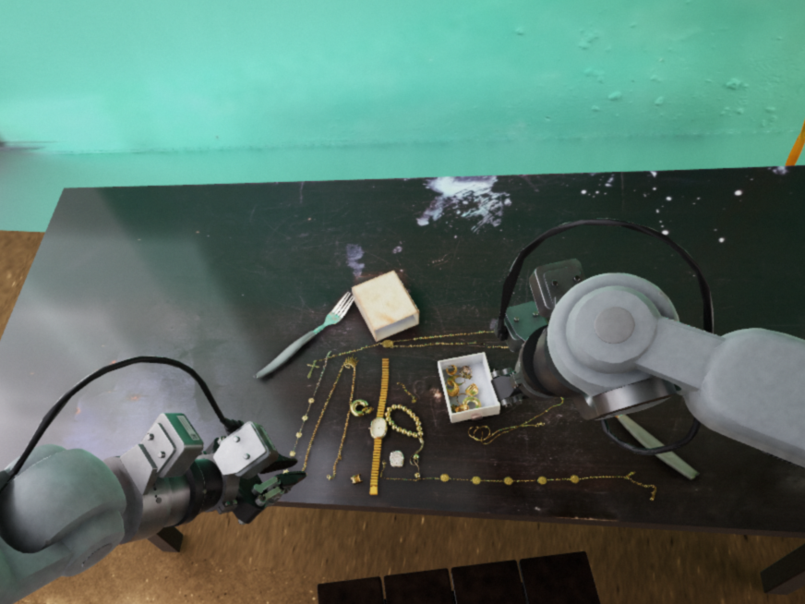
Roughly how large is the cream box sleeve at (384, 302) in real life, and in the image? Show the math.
Actual size ~ 8.9 cm
Edge pixels: (373, 278), (399, 331)
Apparent size = sqrt((399 - 373)**2 + (331 - 278)**2) = 59 px
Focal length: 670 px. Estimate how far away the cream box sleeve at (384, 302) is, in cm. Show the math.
Depth = focal length * actual size / apparent size = 670 * 8.9 / 59 = 101.1 cm
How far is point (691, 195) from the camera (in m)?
1.034
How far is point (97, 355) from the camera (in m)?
1.041
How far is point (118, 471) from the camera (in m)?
0.578
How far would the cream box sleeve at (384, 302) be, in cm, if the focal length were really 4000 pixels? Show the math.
Depth = focal length * actual size / apparent size = 4000 * 8.9 / 59 = 603.4 cm
